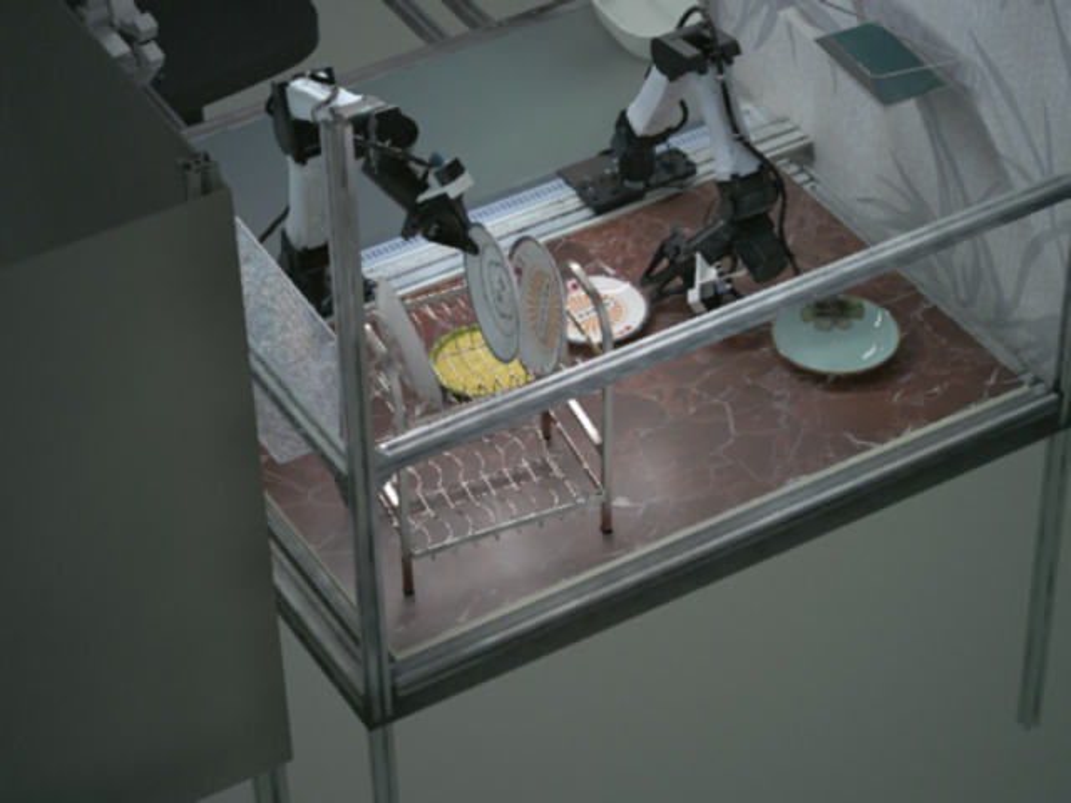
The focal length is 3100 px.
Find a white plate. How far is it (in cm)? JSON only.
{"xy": [489, 293], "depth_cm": 435.0}
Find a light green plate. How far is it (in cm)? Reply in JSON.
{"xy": [837, 332], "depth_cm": 483.4}
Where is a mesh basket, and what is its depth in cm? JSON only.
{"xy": [315, 315], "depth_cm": 432.4}
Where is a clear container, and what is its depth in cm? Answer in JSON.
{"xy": [907, 27], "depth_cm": 482.5}
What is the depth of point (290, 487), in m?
4.597
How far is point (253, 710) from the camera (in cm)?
416.9
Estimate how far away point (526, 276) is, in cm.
437.7
